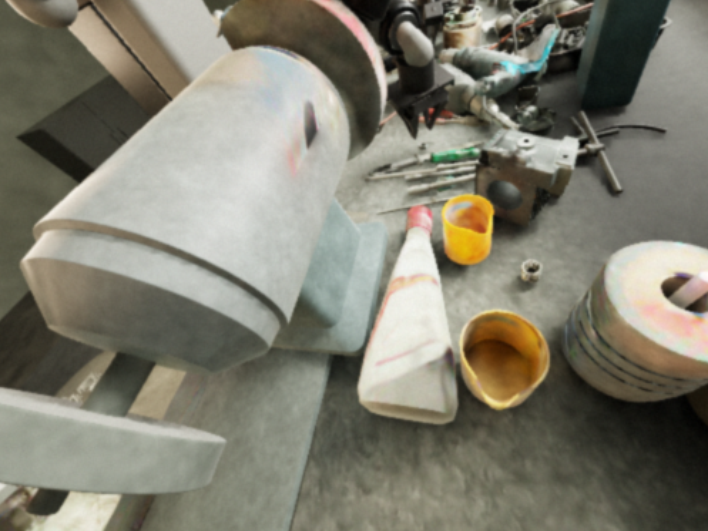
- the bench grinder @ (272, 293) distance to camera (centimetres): 19.7
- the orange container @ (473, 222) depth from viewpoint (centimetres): 39.1
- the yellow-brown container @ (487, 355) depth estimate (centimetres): 31.7
